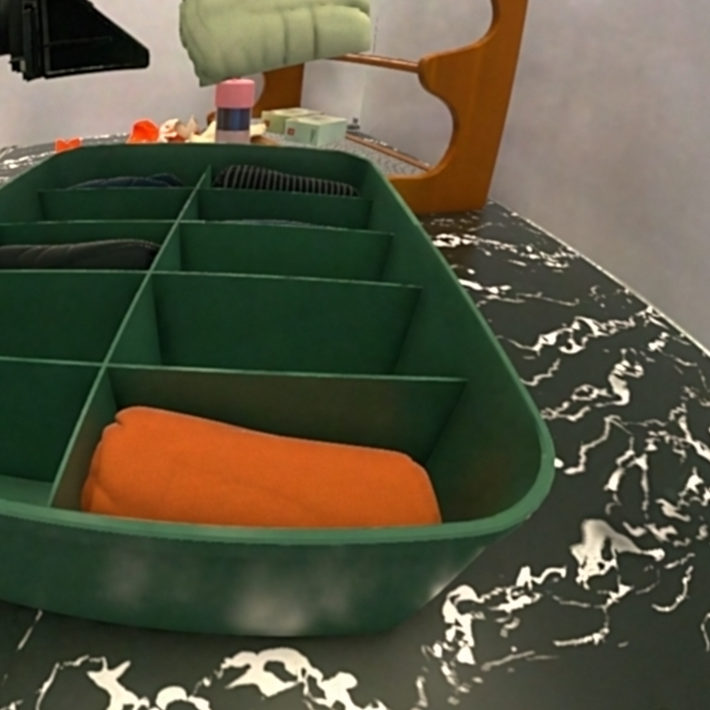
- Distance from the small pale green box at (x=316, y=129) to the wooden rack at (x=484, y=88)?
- 25.8 centimeters.
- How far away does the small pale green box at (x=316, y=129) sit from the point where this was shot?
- 58.7 centimeters.
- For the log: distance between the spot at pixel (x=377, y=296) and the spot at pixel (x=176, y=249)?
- 10.5 centimeters.
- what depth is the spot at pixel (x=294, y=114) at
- 64.3 centimeters.
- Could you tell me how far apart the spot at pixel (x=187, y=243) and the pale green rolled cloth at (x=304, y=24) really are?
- 12.8 centimeters.
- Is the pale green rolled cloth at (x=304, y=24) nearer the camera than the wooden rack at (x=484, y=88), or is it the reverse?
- The pale green rolled cloth.
